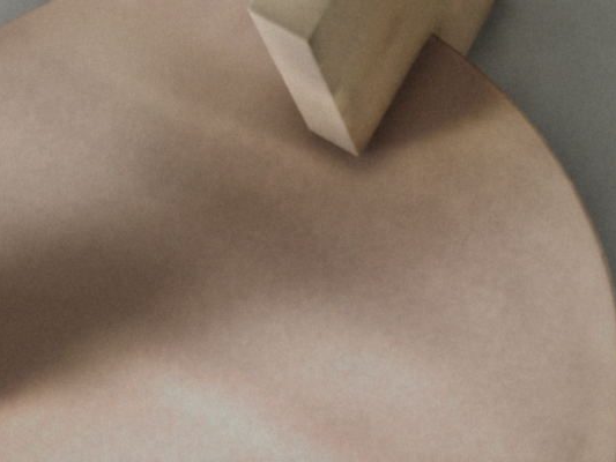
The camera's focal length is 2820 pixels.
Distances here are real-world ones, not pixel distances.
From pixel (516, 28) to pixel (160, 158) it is 8.9 cm.
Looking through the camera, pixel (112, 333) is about 57.0 cm away.
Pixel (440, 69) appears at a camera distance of 56.3 cm.
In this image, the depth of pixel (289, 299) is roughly 56.4 cm.
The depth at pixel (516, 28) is 61.0 cm.
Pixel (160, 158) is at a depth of 57.2 cm.
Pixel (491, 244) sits 55.8 cm from the camera.
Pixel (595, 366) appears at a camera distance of 55.3 cm.
